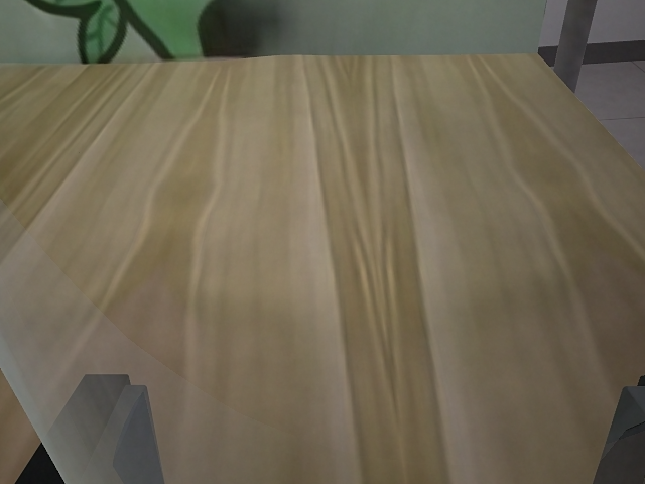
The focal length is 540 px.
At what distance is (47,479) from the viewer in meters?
0.065

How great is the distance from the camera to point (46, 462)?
6.8cm

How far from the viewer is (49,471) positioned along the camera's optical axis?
0.066 meters

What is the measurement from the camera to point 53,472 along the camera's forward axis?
0.066 m

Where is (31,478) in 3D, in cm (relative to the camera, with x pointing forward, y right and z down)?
(6.6, -3.5, 2.8)

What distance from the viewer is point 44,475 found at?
0.066 meters

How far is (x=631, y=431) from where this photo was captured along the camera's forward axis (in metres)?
0.080

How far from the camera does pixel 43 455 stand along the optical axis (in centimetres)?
6.9

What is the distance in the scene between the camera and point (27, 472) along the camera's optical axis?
6.6cm

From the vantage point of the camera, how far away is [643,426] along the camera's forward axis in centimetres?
7.7
